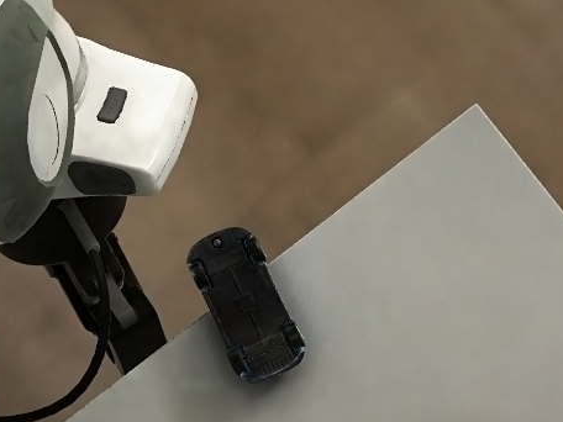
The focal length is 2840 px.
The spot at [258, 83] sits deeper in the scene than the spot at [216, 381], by 0.6 m.
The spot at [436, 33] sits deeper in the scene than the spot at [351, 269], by 0.6 m.
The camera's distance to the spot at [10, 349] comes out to 1.9 m.
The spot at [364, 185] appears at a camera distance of 1.9 m.
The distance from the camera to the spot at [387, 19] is 1.9 m.
